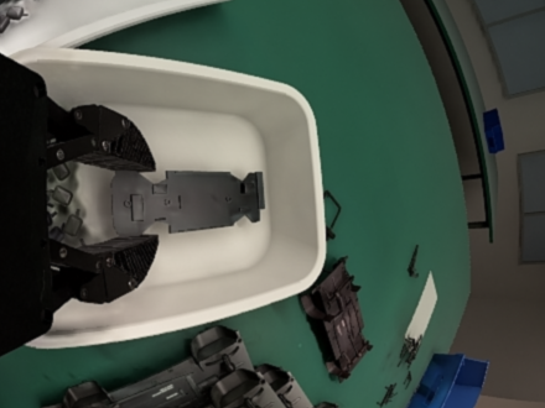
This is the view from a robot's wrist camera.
How far is the spot at (333, 21) from where the picture was taken? I need it in inches. Answer: 15.3 in.
How far is the flat grey chassis at (181, 205) from where the picture was taken? I need it in inches. Answer: 7.7 in.
How far is the spot at (311, 56) from where the picture was taken? I need it in inches. Answer: 13.4 in.
